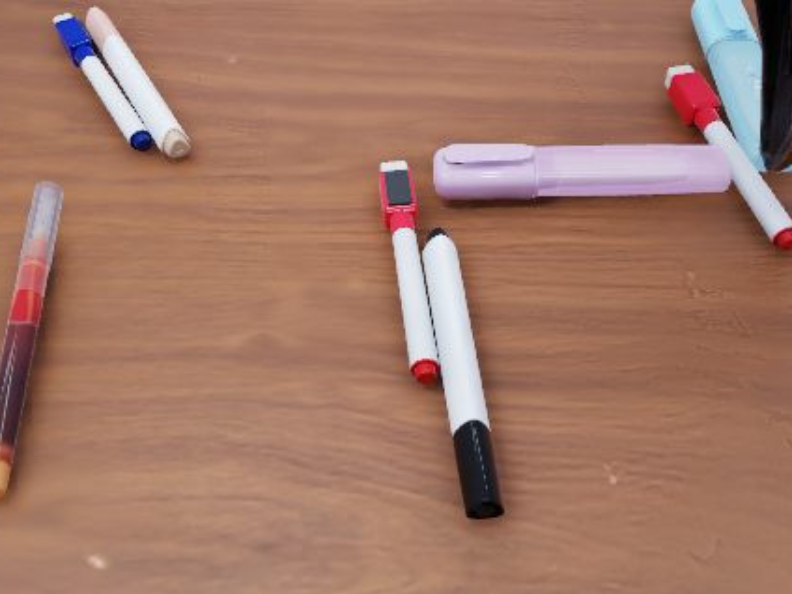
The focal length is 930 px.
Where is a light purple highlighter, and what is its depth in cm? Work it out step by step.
Location: (585, 180)
Opposite edges: (534, 171), (729, 167)
Size in pixels = √((729 − 534)² + (171 − 167)²) = 195 px
True size ≈ 7.9 cm
Distance = focal length × true size ÷ size in pixels = 930 × 7.9 ÷ 195 = 37.7 cm
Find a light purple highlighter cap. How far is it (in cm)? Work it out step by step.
Location: (509, 178)
Opposite edges: (433, 171), (533, 171)
Size in pixels = 533 − 433 = 100 px
True size ≈ 4.0 cm
Distance = focal length × true size ÷ size in pixels = 930 × 4.0 ÷ 100 = 37.2 cm
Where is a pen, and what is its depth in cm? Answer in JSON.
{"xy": [4, 410], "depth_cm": 31.3}
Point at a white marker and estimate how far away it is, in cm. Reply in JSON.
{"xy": [776, 232], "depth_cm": 35.8}
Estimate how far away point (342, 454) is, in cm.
31.0
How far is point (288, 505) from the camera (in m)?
0.298
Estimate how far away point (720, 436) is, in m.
0.309
